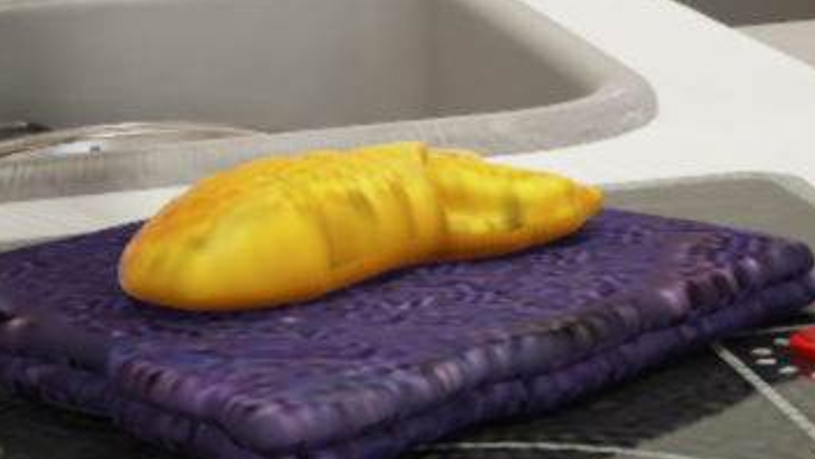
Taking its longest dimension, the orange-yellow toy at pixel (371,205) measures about 7.0 centimeters.
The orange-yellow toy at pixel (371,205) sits 40.1 centimeters from the camera.
